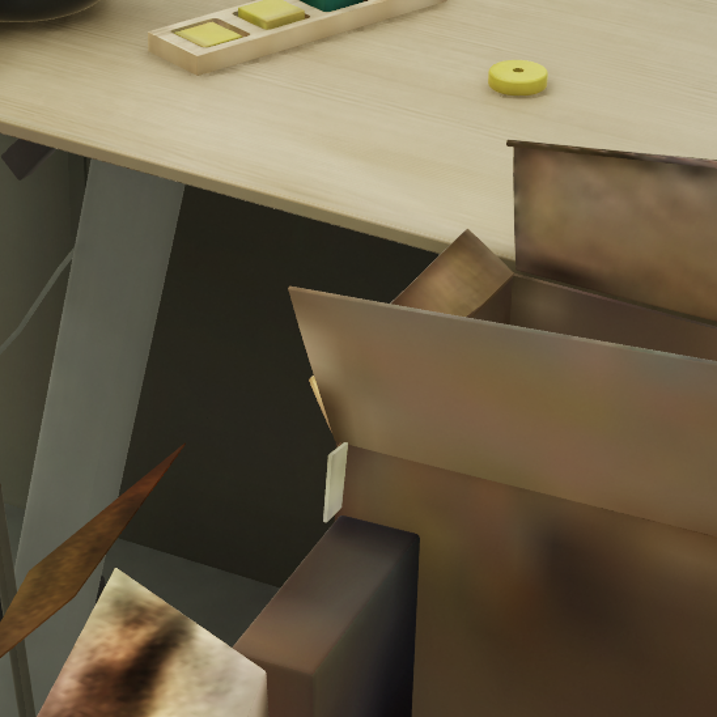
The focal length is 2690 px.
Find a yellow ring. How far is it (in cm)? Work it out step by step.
Position in the image: (526, 71)
Opposite edges: (488, 77), (548, 77)
Apparent size = 548 - 488 = 60 px
Actual size: about 3.8 cm
Depth = focal length * actual size / apparent size = 2690 * 3.8 / 60 = 170.4 cm
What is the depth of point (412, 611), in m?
1.356
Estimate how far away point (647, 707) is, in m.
1.316
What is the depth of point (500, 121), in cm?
166.2
